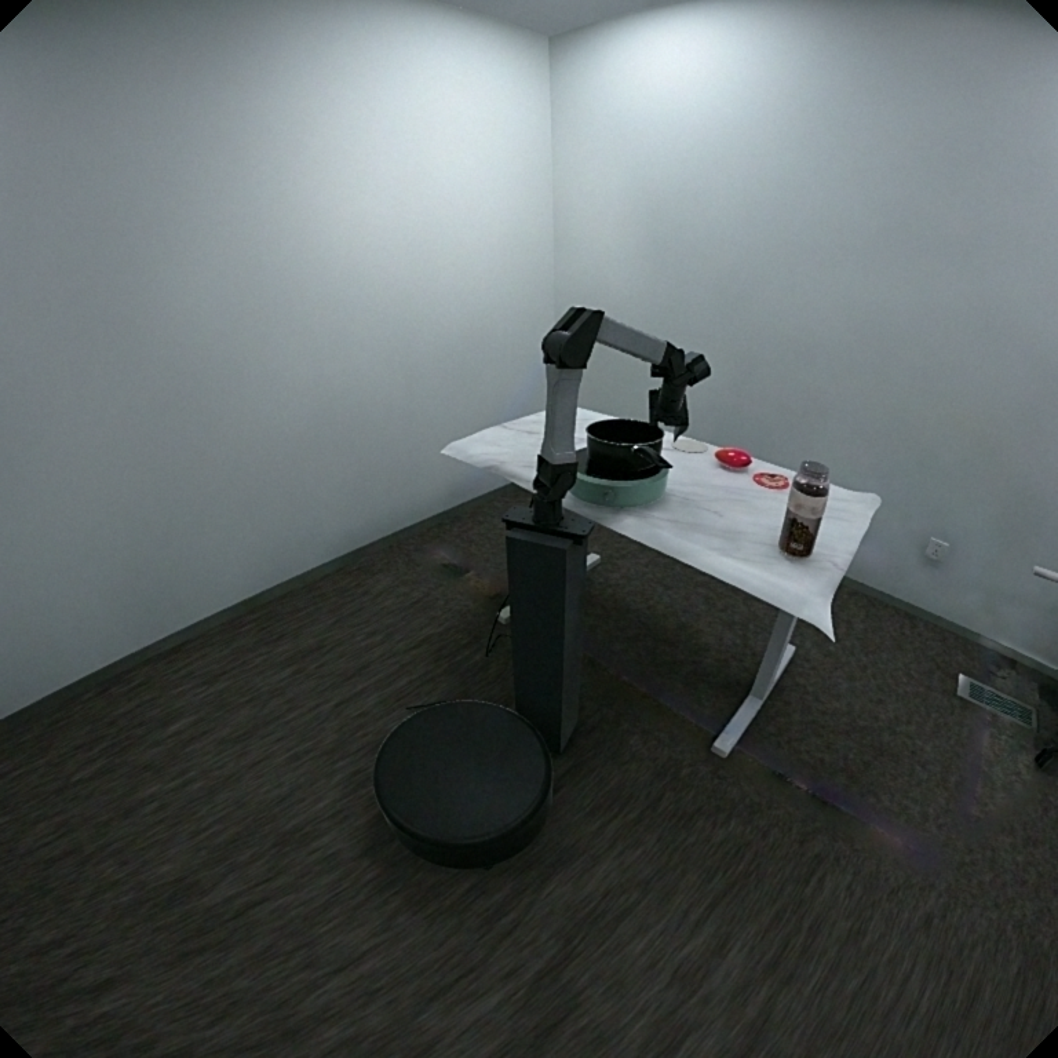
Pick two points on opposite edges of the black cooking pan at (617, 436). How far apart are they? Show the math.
Real span: about 18.4 cm
Edge pixels: (586, 444), (662, 444)
Span in pixels = 662 - 586 = 76 px
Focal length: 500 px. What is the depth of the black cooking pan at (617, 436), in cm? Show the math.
Depth = focal length * real span / span in pixels = 500 * 18.4 / 76 = 121.1 cm
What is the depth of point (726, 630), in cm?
182.8
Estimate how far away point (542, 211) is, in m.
2.346
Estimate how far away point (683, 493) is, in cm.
123.2
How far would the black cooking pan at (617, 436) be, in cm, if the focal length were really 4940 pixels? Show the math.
Depth = focal length * real span / span in pixels = 4940 * 18.4 / 76 = 1196.0 cm
